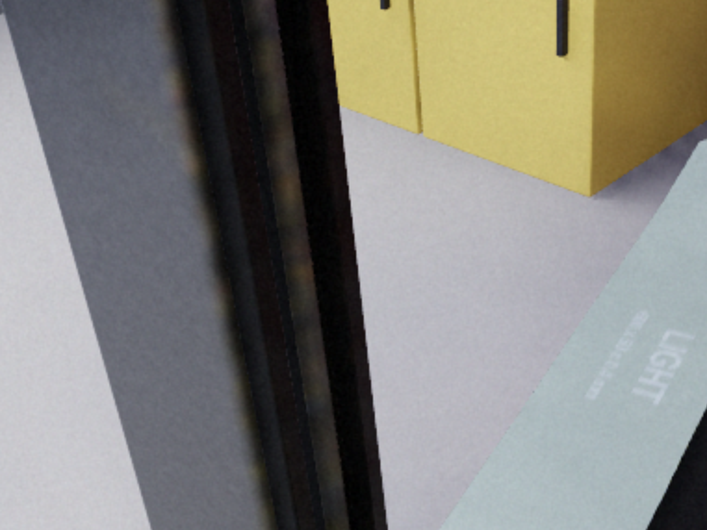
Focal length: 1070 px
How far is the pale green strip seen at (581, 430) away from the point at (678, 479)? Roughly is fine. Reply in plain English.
My estimate is 0.03 meters.

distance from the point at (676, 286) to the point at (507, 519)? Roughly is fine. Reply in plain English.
That's roughly 0.13 meters.

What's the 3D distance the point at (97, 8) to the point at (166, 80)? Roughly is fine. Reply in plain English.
Estimated: 0.04 meters.

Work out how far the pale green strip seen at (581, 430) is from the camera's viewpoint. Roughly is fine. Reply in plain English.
It's 0.33 meters away.

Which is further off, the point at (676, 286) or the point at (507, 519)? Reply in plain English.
The point at (676, 286) is farther.

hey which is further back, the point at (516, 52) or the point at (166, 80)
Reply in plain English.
My answer is the point at (516, 52).

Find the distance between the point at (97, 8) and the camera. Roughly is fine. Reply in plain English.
Close to 0.43 meters.

